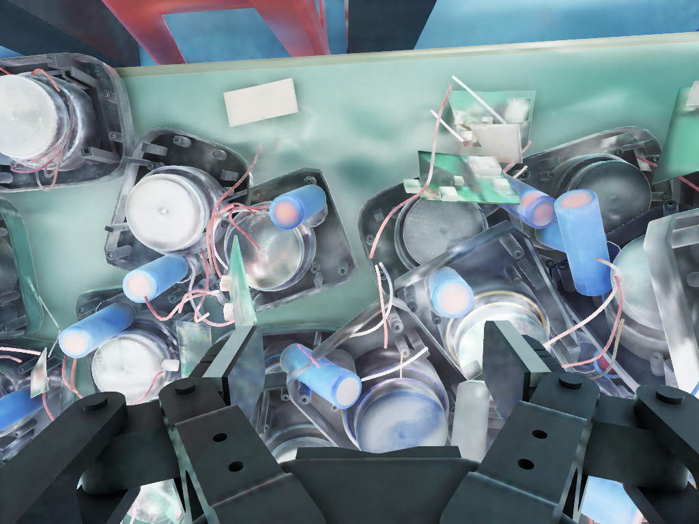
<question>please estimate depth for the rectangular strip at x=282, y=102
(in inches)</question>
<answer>Depth: 13.0 in.</answer>
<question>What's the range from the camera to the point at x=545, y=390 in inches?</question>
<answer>About 4.0 in.</answer>
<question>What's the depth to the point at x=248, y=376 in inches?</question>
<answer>The depth is 5.2 in.</answer>
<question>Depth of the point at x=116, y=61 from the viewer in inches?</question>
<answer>Roughly 36.4 in from the viewpoint.</answer>
